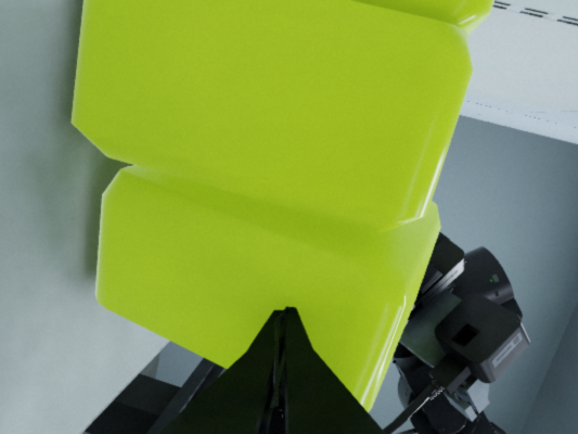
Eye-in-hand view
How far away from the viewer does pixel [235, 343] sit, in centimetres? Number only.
16.1
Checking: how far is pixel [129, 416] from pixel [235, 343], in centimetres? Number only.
29.2
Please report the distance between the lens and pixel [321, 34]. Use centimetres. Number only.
12.5
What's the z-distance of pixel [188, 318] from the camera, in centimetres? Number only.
16.7
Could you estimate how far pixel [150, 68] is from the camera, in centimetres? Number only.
13.7
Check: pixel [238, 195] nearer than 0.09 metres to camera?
no
